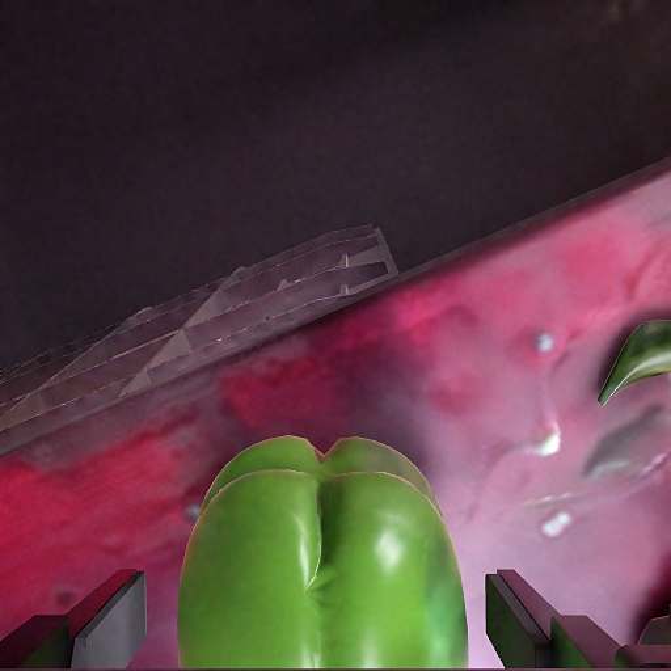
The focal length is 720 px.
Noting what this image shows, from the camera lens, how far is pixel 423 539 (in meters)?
0.145

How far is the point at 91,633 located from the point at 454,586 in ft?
0.239

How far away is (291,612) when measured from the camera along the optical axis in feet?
0.442

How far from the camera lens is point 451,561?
0.152 metres

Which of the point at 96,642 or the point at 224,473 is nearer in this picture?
the point at 96,642

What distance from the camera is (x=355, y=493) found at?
0.146m

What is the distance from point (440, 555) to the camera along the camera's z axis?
14.8 cm

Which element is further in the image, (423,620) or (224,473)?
(224,473)

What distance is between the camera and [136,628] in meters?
0.162

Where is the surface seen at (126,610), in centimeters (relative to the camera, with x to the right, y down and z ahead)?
(-4.5, 5.9, 15.3)

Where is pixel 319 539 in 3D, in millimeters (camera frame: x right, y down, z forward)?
(-3, 40, 142)

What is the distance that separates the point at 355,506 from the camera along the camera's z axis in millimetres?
143

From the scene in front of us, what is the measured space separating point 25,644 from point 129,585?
0.143 ft

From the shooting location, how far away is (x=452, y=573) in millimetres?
151

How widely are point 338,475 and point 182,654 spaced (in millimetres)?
50

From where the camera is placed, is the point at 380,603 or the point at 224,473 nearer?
the point at 380,603
